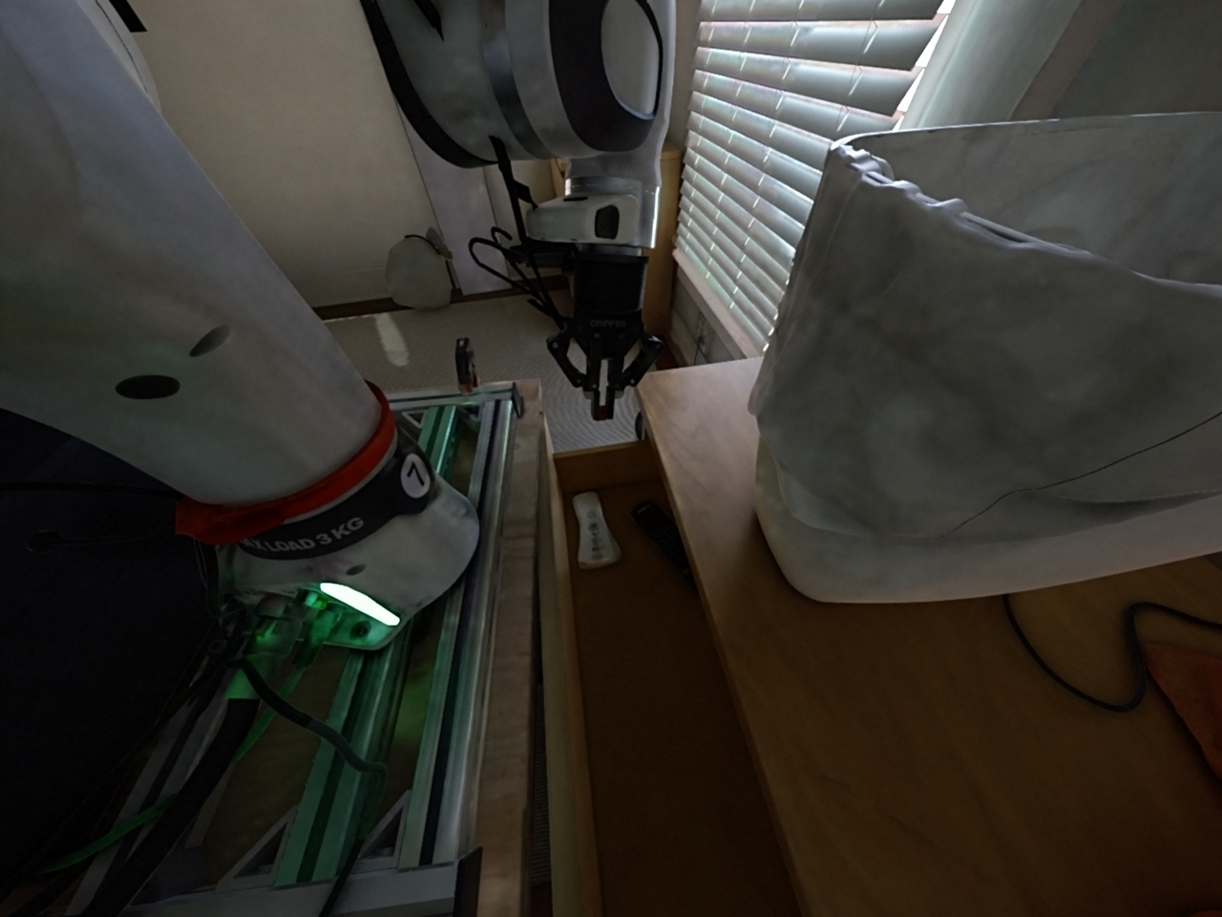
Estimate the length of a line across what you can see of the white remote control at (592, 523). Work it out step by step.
Actual size ≈ 13.1 cm
Endpoints: (586, 492), (601, 566)
Size in pixels = √((601 − 586)² + (566 − 492)²) = 76 px
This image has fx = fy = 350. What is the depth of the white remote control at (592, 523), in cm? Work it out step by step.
Depth = focal length × actual size / size in pixels = 350 × 13.1 / 76 = 60.3 cm
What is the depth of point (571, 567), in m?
0.572
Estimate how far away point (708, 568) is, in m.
0.341
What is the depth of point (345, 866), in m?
0.215
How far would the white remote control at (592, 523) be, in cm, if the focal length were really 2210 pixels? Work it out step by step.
Depth = focal length × actual size / size in pixels = 2210 × 13.1 / 76 = 380.9 cm
